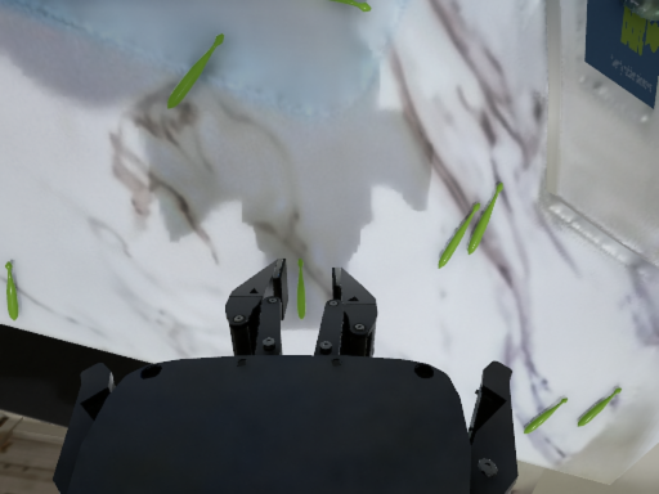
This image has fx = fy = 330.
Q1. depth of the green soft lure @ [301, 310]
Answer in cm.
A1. 21.4 cm

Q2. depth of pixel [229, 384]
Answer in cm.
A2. 7.1 cm

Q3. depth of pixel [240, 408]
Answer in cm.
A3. 6.6 cm

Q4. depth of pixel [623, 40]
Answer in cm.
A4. 14.2 cm

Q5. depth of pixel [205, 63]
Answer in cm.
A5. 15.9 cm

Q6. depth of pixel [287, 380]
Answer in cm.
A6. 7.2 cm

